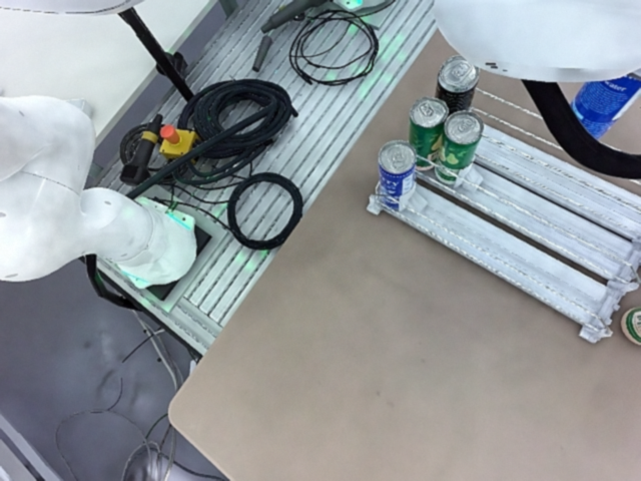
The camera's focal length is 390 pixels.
<question>The white can rack seen at column 425, row 204 and the blue can seen at column 393, row 155: which of them is farther from the lens? Reply in plain English.</question>
<answer>The farther one is the white can rack.</answer>
<question>What distance separates the green can seen at column 463, row 142 from the camera? Reply in plain English.</question>
<answer>Approximately 0.524 m.</answer>
<question>What's the camera depth reading for the emergency stop switch seen at column 169, row 148? Reply in plain English.</question>
<answer>The emergency stop switch seen at column 169, row 148 sits about 0.900 m away.</answer>
